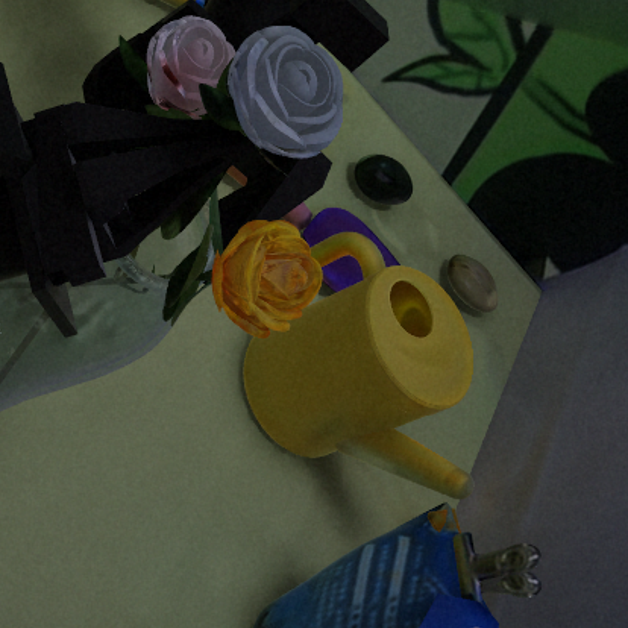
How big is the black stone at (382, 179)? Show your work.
True size: about 4.3 cm
Edges: (355, 179), (410, 179)
Size in pixels = 410 - 355 = 55 px
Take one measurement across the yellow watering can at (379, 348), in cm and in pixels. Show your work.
True size: about 12.6 cm
Edges: (349, 456), (403, 265)
Size in pixels = sqrt((403 - 349)^2 + (456 - 265)^2) = 198 px
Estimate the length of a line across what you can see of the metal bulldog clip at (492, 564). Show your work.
True size: about 4.6 cm
Edges: (456, 569), (541, 559)
Size in pixels = sqrt((541 - 456)^2 + (569 - 559)^2) = 86 px
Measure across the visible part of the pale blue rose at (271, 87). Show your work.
True size: about 5.1 cm
Edges: (236, 52), (328, 144)
Size in pixels = sqrt((328 - 236)^2 + (144 - 52)^2) = 130 px
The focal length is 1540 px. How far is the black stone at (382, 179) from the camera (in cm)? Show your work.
Depth = focal length * true size / size in pixels = 1540 * 4.3 / 55 = 120.4 cm
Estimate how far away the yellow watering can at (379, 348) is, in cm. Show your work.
Depth = focal length * true size / size in pixels = 1540 * 12.6 / 198 = 98.0 cm
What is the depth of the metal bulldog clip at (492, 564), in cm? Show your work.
Depth = focal length * true size / size in pixels = 1540 * 4.6 / 86 = 82.4 cm
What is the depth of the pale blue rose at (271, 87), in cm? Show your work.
Depth = focal length * true size / size in pixels = 1540 * 5.1 / 130 = 60.4 cm
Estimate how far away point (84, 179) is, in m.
0.61
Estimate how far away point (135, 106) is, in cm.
72.5
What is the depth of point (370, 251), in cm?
97.5
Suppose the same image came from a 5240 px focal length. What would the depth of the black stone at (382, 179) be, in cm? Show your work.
Depth = focal length * true size / size in pixels = 5240 * 4.3 / 55 = 409.7 cm
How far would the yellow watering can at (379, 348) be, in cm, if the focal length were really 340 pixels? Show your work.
Depth = focal length * true size / size in pixels = 340 * 12.6 / 198 = 21.6 cm
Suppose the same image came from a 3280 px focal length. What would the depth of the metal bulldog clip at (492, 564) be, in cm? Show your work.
Depth = focal length * true size / size in pixels = 3280 * 4.6 / 86 = 175.4 cm
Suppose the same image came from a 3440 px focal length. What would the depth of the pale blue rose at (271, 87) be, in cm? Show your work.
Depth = focal length * true size / size in pixels = 3440 * 5.1 / 130 = 135.0 cm
